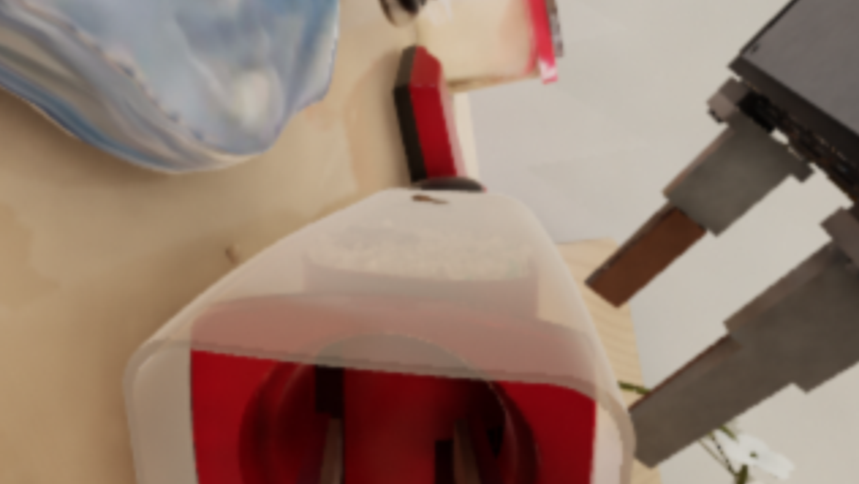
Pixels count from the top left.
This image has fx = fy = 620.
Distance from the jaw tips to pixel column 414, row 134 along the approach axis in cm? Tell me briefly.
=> Pixel column 414, row 134: 28.2 cm.
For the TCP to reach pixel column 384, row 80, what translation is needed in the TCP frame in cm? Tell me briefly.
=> Should be 0.4 cm left, 8.1 cm up and 29.9 cm forward.
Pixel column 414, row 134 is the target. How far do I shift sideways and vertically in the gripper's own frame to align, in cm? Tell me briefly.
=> The gripper should go 1.7 cm right and 4.5 cm up.
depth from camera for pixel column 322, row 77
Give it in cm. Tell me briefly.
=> It's about 23.1 cm away.
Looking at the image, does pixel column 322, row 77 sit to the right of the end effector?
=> Nope.
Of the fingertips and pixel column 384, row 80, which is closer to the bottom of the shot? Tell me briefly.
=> The fingertips are nearer the bottom of the shot than pixel column 384, row 80.
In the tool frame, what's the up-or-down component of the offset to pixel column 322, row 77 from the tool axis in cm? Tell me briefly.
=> A correction of 9.1 cm up.
